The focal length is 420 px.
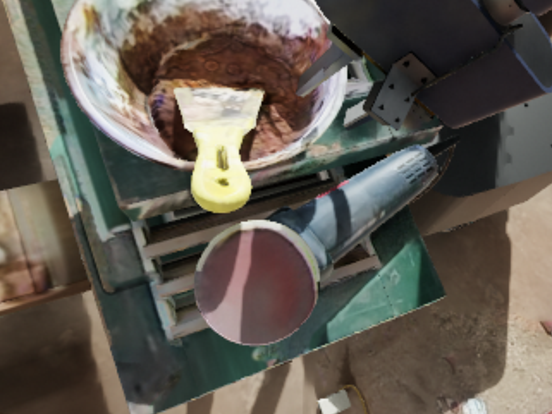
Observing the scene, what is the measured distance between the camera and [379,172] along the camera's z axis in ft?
1.386

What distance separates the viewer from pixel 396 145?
0.460 m

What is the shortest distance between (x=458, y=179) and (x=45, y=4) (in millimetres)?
749

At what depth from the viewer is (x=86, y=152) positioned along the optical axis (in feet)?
1.614

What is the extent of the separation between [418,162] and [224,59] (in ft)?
0.709

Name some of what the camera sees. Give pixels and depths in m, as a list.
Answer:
- angle grinder [239,279]: 0.322 m
- yellow handled putty knife [222,121]: 0.398 m

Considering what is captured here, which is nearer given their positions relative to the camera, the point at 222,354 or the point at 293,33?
the point at 222,354

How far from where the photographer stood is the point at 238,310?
0.319 m

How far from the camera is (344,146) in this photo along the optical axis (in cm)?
44.1

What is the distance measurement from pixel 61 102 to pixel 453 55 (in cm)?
39.7

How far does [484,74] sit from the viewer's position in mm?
267

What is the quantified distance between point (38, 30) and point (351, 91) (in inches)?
12.69

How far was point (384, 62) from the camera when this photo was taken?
0.296 metres

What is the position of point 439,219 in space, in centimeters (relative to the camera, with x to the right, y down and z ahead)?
(44.1, 3.1, 102.1)

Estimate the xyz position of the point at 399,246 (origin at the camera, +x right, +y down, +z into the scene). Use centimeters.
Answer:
(14.5, 4.5, 44.3)

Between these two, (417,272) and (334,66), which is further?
(417,272)

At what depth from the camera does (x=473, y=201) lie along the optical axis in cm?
95.6

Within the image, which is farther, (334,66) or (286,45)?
(286,45)
